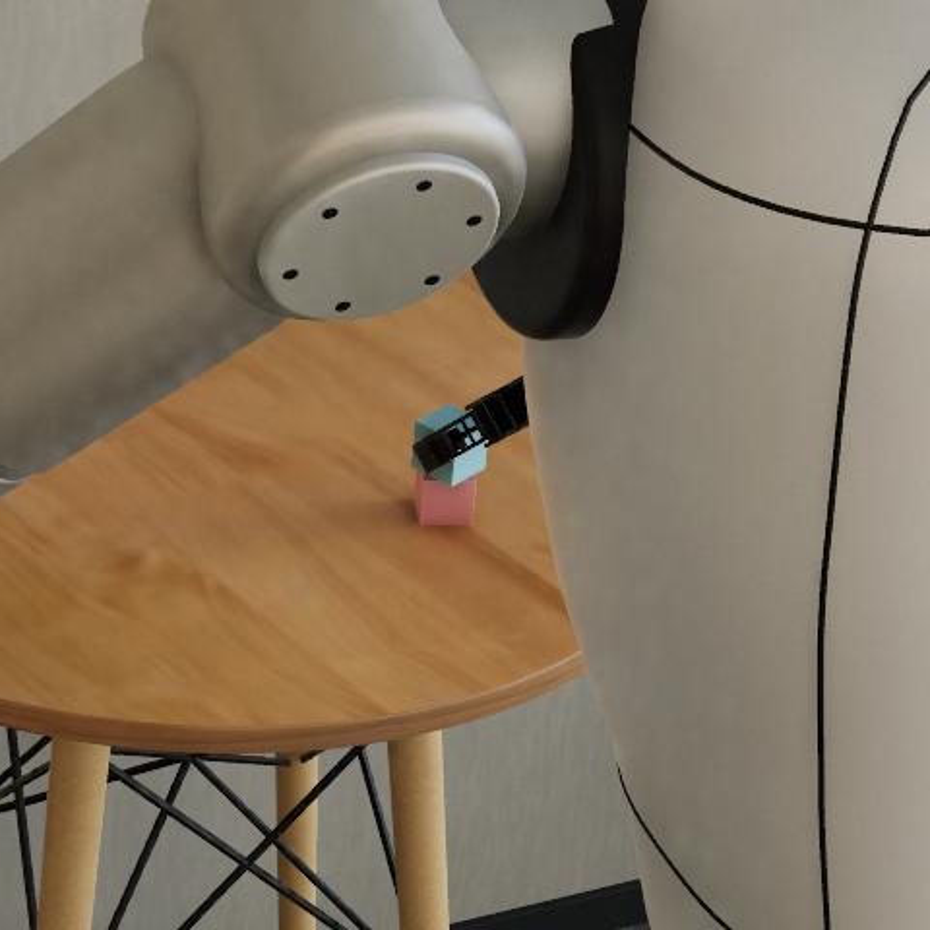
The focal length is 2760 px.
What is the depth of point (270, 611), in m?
1.474
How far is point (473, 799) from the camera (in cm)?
231.2
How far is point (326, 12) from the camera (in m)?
0.758
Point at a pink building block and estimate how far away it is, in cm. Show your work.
Pixel: (450, 502)
Opposite edges: (414, 497), (474, 497)
Apparent size = 474 - 414 = 60 px
Actual size ≈ 3.5 cm
Depth = focal length * actual size / apparent size = 2760 * 3.5 / 60 = 161.0 cm
